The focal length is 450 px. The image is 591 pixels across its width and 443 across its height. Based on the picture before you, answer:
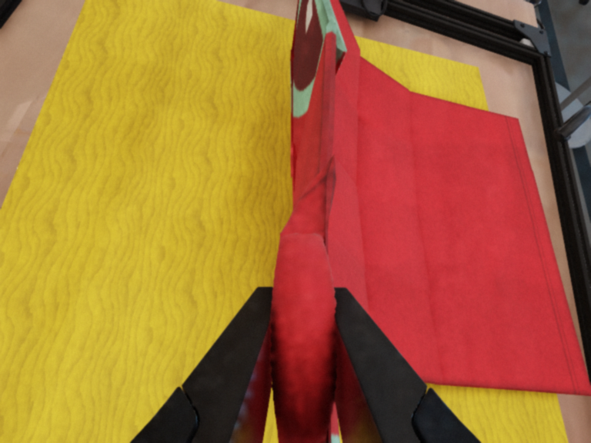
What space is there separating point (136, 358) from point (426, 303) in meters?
0.232

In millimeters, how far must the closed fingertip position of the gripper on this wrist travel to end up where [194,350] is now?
237

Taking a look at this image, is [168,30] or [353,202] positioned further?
[168,30]

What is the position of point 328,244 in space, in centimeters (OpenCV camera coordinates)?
(2.1, 1.4, 28.3)

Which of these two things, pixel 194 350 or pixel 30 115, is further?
pixel 30 115

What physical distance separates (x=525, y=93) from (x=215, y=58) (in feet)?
1.684

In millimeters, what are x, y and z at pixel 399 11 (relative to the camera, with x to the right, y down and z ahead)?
(161, -328, 696)

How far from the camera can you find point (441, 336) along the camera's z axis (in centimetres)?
36.8

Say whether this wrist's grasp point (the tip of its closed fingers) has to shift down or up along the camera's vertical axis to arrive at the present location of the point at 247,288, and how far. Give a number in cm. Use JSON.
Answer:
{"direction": "down", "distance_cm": 3.3}

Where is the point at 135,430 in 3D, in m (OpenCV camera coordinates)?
(-0.102, 0.133, 0.285)

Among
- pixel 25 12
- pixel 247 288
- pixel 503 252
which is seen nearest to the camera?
pixel 247 288

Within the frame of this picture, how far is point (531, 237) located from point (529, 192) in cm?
5.7

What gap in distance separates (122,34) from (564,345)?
0.502m

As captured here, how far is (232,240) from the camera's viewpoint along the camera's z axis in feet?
1.195

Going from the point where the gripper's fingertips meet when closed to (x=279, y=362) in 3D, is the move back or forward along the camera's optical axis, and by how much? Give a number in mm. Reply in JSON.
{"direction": "back", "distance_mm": 19}

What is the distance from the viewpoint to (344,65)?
0.406 metres

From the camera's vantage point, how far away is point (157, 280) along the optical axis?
33.3 centimetres

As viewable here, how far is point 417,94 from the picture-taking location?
0.502 meters

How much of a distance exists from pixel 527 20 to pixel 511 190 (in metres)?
0.518

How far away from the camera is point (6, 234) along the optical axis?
32.0cm

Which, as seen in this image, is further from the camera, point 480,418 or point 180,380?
point 480,418

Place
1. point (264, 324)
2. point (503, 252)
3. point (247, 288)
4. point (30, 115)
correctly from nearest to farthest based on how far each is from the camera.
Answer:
point (264, 324) → point (247, 288) → point (503, 252) → point (30, 115)

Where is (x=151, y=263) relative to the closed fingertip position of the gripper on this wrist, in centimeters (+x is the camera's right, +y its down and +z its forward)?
(-11.0, 1.2, 23.5)

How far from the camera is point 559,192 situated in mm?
608

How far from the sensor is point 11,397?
27.6 cm

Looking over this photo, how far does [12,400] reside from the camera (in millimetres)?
275

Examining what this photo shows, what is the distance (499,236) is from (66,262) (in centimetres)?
38.2
